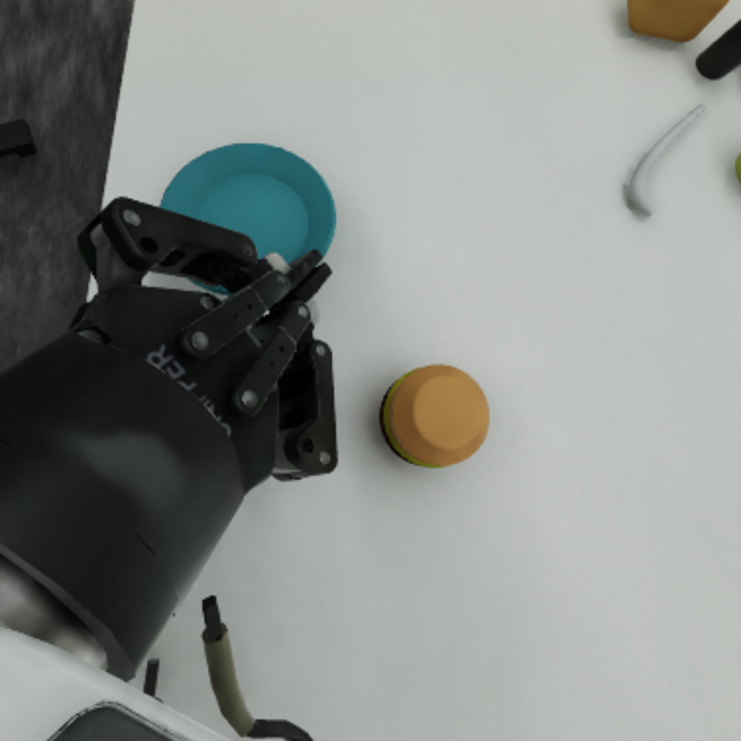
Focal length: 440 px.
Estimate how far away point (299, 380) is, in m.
0.207
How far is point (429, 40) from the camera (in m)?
0.335
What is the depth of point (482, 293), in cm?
28.9
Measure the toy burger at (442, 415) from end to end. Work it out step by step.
Real size: about 5.6 cm
Endpoints: (379, 415), (488, 415)
Size in the image = 488 - 379 = 109 px
